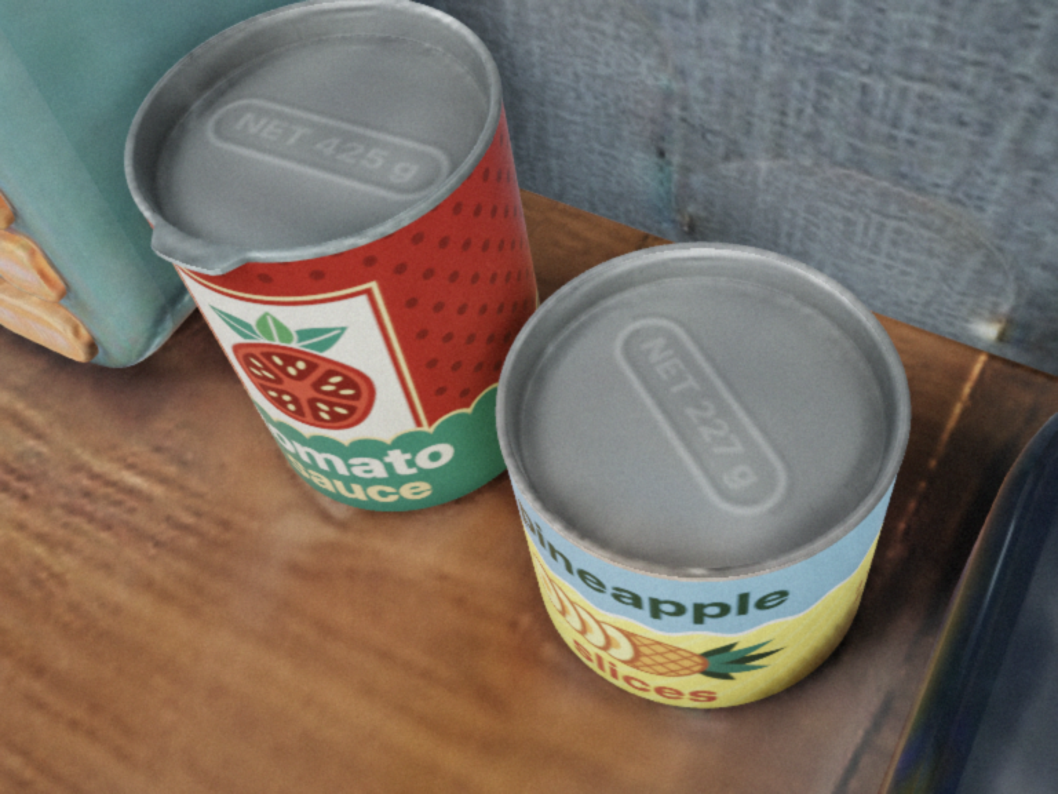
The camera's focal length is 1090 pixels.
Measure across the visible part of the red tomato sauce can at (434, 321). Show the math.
Actual span ~ 6.1 cm
Edge pixels: (257, 409), (534, 273)
Span in pixels = sqrt((534 - 257)**2 + (409 - 273)**2) = 309 px
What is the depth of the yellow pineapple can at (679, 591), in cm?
19.0
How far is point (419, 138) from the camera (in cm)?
19.1
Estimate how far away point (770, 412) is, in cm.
18.0
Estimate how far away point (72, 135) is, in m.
0.201
